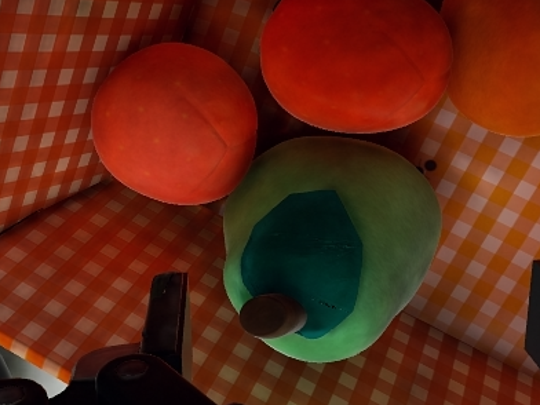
**left/right + up/down from the gripper axis to the green pear plush seen at (x=320, y=212)
Measure in mm. Number only. Positive means right and down.**
(-3, -8)

**Q: in the tool frame, how should the end effector translate to align with the red plush fruit seen at (x=325, y=55)? Measure in mm. Number only. Use signs: + is right and down.**
(-2, -46)

**For the next grasp on the point at (x=445, y=364), shift left or shift right?**
right

**The point at (x=445, y=364) relative to the end effector axis, up/down, as seen from the wrist camera? Measure in mm. Number only. Use signs: + is down.**
55

**would 50 millimeters of forward travel leave the gripper short of the green pear plush seen at (x=320, y=212)**
No.

**Need depth of the red plush fruit seen at (x=325, y=55) from the camera. Measure in mm. Number only.**
196

